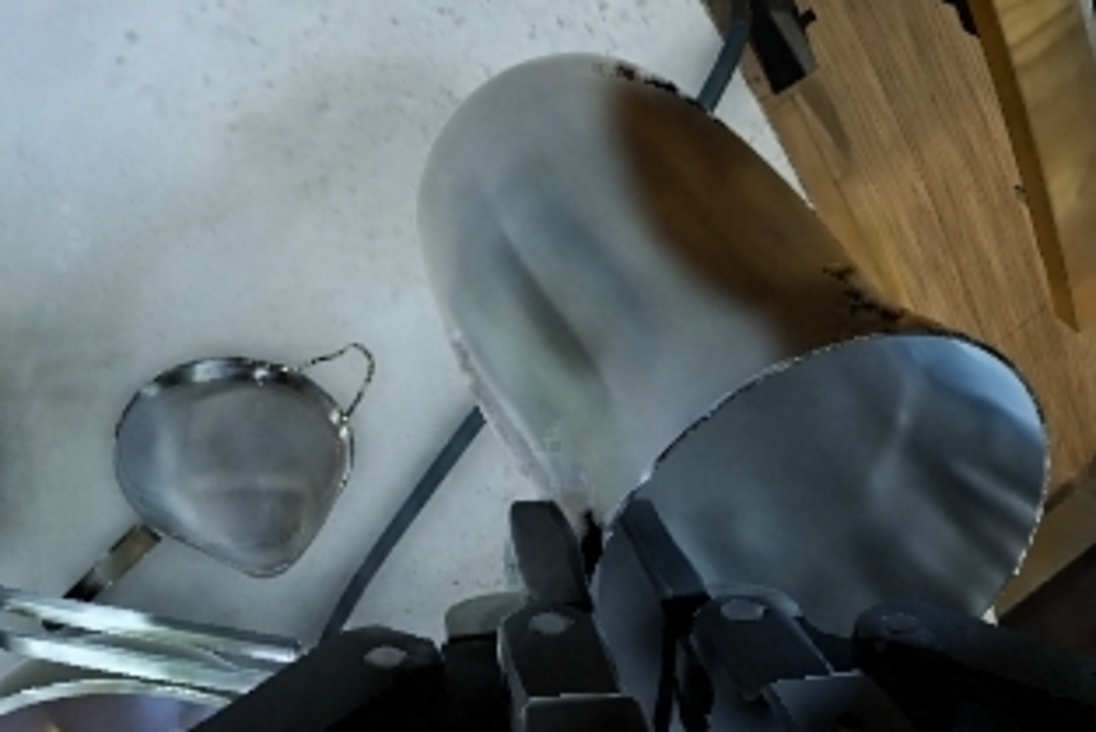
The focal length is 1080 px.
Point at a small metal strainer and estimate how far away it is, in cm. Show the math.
Pixel: (278, 443)
Endpoints: (201, 357), (228, 567)
Size in the image = √((228 − 201)² + (567 − 357)²) = 212 px
Actual size ≈ 8.7 cm
Distance from the camera = focal length × actual size / size in the image = 1080 × 8.7 / 212 = 44.3 cm
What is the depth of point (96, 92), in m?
0.382
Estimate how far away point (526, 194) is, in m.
0.209
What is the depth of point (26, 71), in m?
0.373
